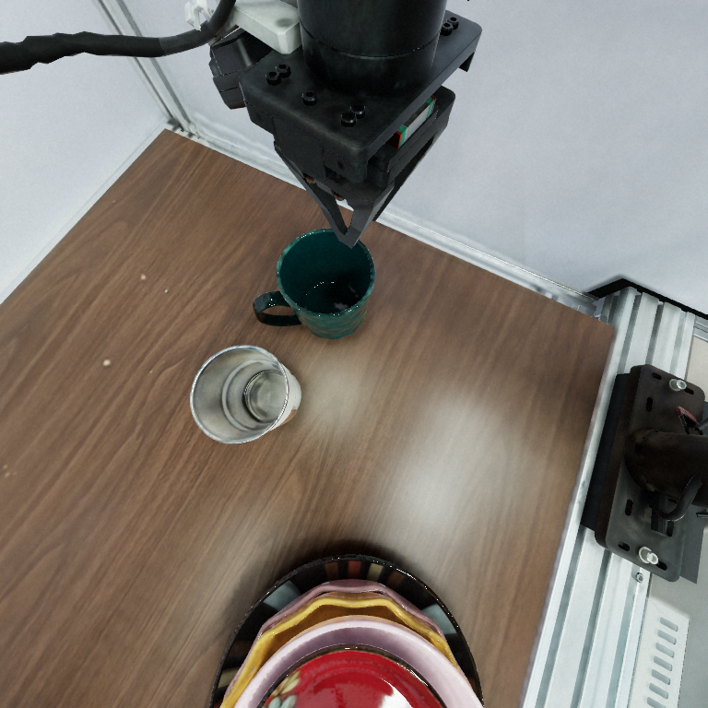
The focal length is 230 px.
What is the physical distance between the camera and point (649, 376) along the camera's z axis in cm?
25.2

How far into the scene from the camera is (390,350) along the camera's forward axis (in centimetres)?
27.8

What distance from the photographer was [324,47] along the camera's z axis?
8.4cm

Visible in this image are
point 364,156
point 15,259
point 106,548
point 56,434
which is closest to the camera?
point 364,156

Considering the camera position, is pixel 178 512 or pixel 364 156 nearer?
pixel 364 156

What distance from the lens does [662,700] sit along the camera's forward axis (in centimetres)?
21.1

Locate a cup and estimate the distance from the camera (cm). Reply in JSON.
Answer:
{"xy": [263, 401], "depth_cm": 24.9}

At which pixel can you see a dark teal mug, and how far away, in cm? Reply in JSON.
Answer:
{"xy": [325, 294], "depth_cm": 28.4}

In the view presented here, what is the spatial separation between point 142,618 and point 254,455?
0.171 meters

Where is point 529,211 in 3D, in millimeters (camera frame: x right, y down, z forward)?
(218, -176, 281)

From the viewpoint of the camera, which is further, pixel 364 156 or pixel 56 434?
pixel 56 434

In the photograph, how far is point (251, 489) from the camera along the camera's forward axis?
0.242m

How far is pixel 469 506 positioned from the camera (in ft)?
0.797

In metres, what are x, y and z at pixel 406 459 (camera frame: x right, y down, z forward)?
(0.058, 0.117, 0.252)

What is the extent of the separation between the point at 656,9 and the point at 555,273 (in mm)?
242

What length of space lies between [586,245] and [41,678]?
0.722 metres

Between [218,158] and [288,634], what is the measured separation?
1.837 ft

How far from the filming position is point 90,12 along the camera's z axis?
0.882ft

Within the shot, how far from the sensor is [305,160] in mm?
103
